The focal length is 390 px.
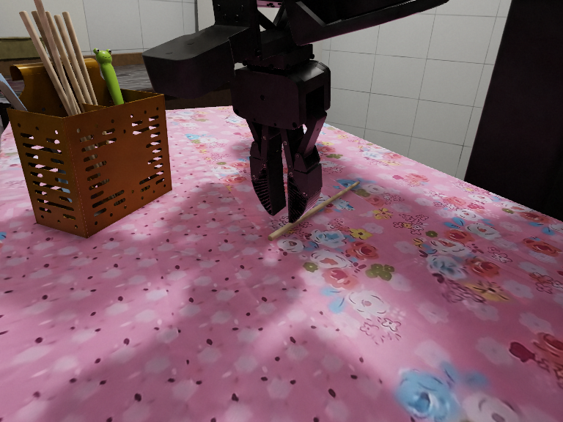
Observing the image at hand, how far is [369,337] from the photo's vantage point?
12.24 inches

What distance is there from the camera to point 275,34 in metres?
0.328

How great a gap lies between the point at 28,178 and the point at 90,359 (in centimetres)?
24.1

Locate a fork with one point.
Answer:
(113, 85)

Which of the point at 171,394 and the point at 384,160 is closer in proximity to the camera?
the point at 171,394

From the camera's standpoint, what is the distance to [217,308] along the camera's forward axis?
1.093ft

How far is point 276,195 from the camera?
0.444m

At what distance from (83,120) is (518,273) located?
46.4 cm

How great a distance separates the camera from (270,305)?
0.340 meters

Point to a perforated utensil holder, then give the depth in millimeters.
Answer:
(124, 165), 453 millimeters

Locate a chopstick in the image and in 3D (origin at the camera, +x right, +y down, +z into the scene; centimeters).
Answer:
(311, 212), at (3.8, 0.1, 49.6)

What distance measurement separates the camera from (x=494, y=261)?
16.56 inches

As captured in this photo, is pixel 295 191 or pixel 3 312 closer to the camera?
pixel 3 312

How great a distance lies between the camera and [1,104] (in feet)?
4.019

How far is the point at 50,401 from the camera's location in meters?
0.248

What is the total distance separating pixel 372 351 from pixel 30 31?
0.448 metres

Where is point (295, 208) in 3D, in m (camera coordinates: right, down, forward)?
(0.015, -0.003, 0.421)

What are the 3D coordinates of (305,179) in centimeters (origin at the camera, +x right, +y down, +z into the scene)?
(2.4, -3.1, 39.2)

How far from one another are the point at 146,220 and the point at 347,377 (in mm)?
301

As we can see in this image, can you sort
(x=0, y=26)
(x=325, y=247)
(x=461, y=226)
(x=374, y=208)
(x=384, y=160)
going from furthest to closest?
(x=0, y=26), (x=384, y=160), (x=374, y=208), (x=461, y=226), (x=325, y=247)
